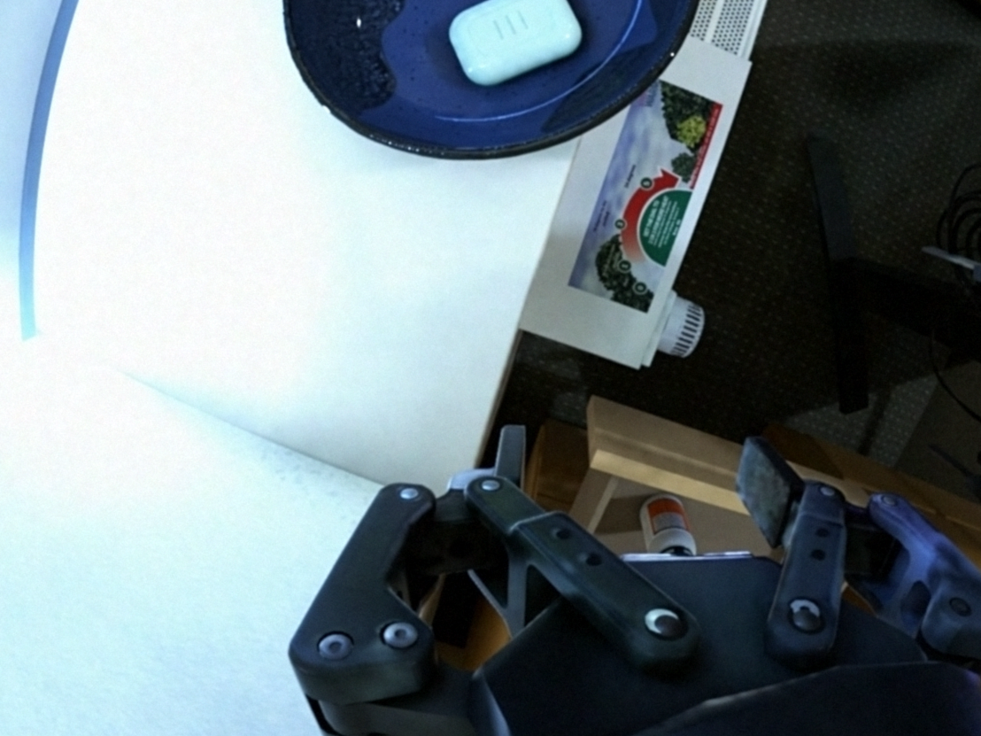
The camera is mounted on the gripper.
Does the container at column 669, row 529 sit on the left-hand side of the gripper in this picture? Write 1 for yes and 0 for no. 0
Operator question: how far should I jog the arm left/right and up/down to center on point column 144, row 525? (Unit: centimetres) Left by 24.2 cm, down by 6.0 cm.
How far would my fingertips travel in a straight line to get to point column 619, row 247? (Unit: centimetres) About 28.4 cm.
fingertips to the container at column 669, row 529, forward component along the gripper's axis only? (Unit: centimetres) About 26.1 cm.
How far forward of the tool tip is point column 144, row 525, along the tool axis? (Unit: centimetres) About 0.8 cm.
